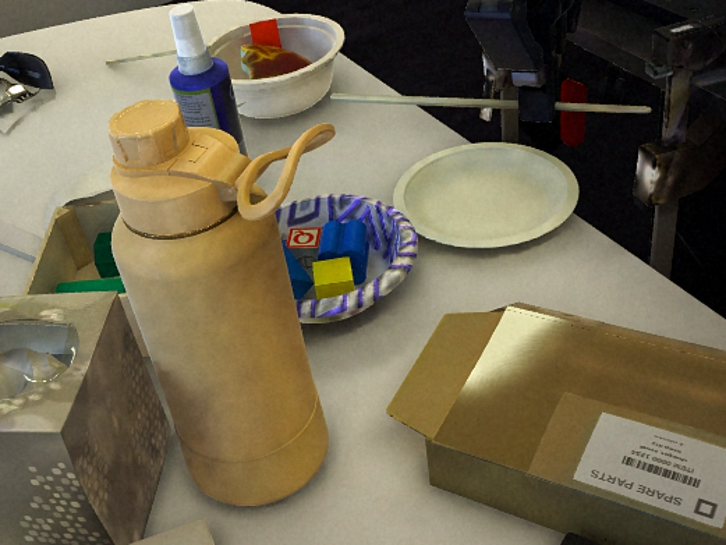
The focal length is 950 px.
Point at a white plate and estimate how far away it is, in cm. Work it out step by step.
Pixel: (513, 198)
Endpoints: (392, 195), (578, 195)
Size in the image = 578 - 392 = 186 px
Real size: about 15.0 cm
Distance = focal length * real size / size in the image = 950 * 15.0 / 186 = 76.6 cm
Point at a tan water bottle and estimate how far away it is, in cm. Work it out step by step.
Pixel: (245, 377)
Endpoints: (153, 367), (302, 331)
Size in the image = sqrt((302 - 153)^2 + (367 - 331)^2) = 153 px
Real size: about 8.9 cm
Distance = focal length * real size / size in the image = 950 * 8.9 / 153 = 55.3 cm
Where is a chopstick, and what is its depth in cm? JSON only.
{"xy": [376, 99], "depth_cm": 64.8}
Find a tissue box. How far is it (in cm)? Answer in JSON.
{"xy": [39, 459], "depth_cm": 51.6}
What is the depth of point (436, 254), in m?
0.762
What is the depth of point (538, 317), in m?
0.614
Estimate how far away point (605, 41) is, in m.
0.689
